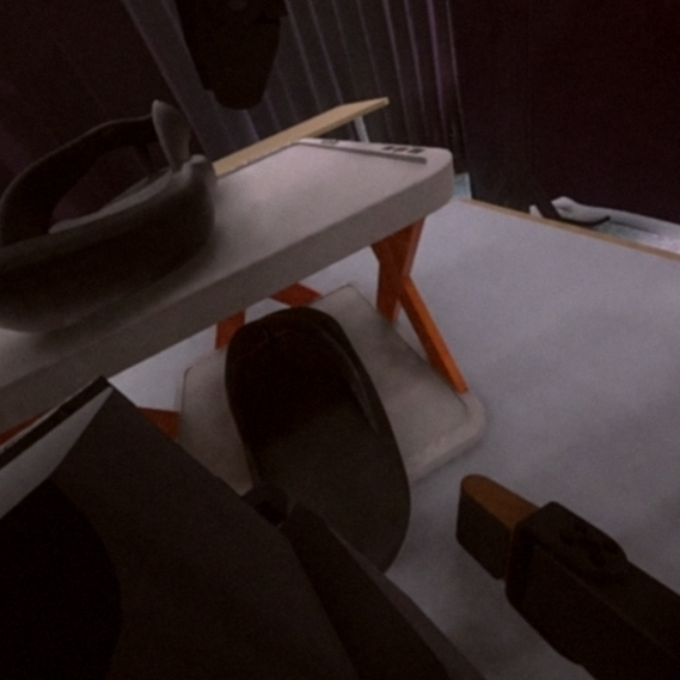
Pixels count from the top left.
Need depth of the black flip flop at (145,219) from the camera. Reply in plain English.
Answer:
10 cm or so.
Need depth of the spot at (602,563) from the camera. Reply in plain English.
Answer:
9 cm or so.
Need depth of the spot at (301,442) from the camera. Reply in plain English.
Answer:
22 cm or so.
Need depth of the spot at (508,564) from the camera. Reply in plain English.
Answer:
11 cm or so.
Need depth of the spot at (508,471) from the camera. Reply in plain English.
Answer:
19 cm or so.
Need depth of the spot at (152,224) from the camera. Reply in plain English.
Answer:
10 cm or so.
